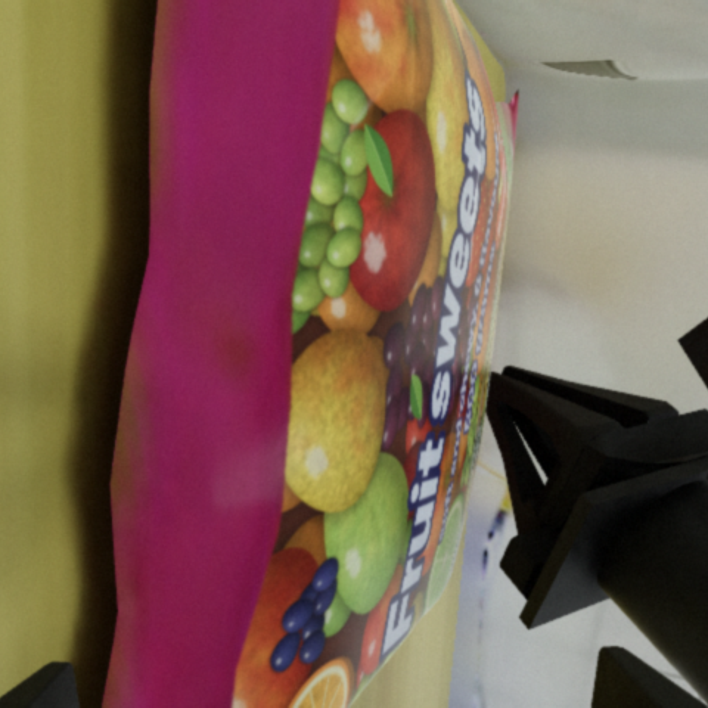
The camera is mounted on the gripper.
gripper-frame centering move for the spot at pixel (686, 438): Right 135 millimeters, then down 56 millimeters.
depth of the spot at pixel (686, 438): 302 millimeters.
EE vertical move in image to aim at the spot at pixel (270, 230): Up.
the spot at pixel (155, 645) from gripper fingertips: 48 millimeters.
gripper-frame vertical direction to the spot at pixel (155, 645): Down.
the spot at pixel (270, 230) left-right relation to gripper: Left.
